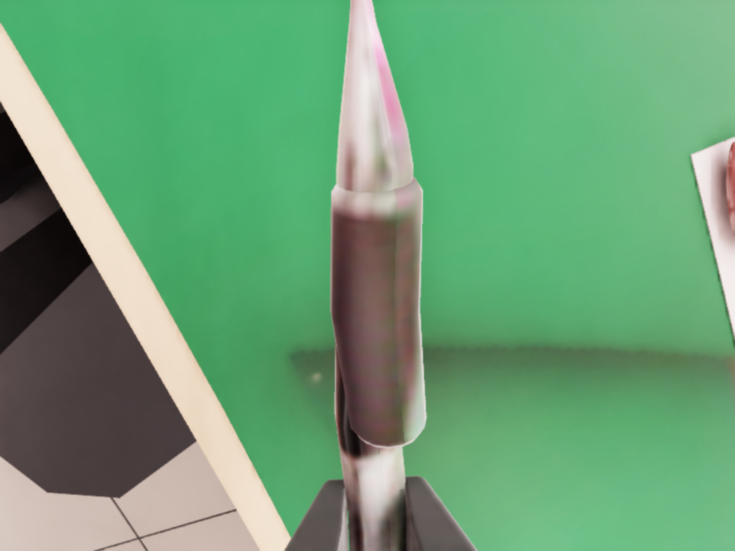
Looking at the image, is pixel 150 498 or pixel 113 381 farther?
pixel 150 498

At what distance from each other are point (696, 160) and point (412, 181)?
0.084 m

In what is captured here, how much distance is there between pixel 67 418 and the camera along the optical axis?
76.2 cm

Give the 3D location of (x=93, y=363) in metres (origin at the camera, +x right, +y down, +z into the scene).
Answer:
(-0.301, 0.096, 0.732)

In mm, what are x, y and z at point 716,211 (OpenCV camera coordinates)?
(73, -13, 140)

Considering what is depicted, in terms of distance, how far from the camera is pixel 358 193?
7.7 cm

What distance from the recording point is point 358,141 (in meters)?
0.075

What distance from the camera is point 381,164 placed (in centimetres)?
7.5

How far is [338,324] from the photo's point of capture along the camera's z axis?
8.6 centimetres

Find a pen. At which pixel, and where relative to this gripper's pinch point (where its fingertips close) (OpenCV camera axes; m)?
(377, 323), offset (0.000, -0.032, -0.024)

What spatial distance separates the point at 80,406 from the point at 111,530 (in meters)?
0.519

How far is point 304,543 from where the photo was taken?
0.082 metres

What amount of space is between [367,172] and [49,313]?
71.9cm

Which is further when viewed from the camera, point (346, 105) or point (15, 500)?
point (15, 500)

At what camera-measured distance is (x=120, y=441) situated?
2.542 ft

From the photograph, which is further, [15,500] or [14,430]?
[15,500]

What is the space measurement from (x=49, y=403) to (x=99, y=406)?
5.6 centimetres

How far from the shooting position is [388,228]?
78mm
